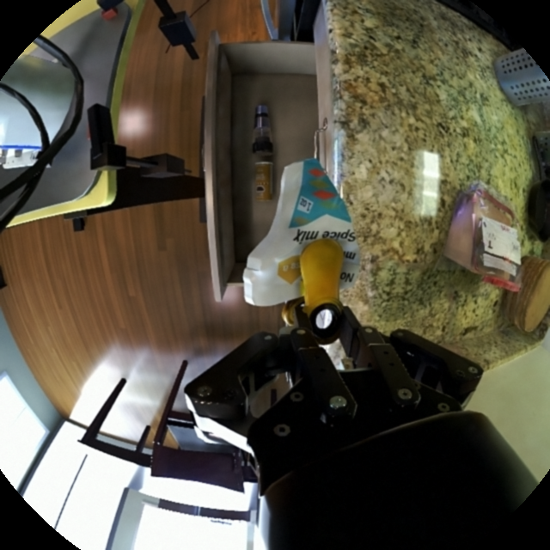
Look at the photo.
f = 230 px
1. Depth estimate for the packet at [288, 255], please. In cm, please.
14.0 cm
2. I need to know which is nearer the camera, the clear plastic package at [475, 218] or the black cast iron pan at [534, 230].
The clear plastic package
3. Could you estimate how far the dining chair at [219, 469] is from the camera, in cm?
75.9 cm
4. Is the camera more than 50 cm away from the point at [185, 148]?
Yes
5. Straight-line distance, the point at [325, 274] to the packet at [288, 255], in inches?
1.2 in
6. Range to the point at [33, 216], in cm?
22.9 cm
